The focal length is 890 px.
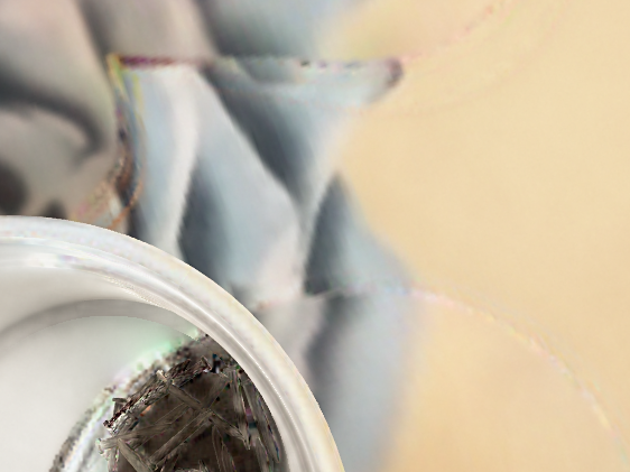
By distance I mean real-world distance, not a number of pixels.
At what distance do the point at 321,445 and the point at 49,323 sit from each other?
0.10 metres

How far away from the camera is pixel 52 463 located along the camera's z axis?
216 millimetres

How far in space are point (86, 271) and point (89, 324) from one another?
61 millimetres

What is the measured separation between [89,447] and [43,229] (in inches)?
3.46

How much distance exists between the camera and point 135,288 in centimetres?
16.7

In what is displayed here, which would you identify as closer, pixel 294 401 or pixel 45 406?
pixel 294 401

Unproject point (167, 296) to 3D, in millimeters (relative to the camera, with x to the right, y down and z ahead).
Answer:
(-27, 11, 159)

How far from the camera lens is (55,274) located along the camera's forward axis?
0.17 m

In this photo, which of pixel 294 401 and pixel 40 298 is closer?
pixel 294 401

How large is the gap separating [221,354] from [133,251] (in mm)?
74

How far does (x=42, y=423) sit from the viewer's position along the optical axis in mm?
217

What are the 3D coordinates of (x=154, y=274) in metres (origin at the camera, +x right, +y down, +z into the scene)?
(-0.027, 0.006, 0.146)

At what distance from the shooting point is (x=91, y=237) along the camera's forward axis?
0.481 ft

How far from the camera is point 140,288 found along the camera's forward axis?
0.529 feet

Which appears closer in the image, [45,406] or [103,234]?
[103,234]

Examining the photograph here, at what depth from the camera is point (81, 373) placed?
218mm

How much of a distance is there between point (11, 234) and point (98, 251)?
15 mm

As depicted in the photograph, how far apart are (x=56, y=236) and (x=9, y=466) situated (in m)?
0.10

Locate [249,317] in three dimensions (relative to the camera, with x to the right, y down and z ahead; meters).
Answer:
(-0.011, 0.013, 0.145)

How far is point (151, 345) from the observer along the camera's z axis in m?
0.22

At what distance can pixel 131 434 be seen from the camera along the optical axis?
21.0 cm
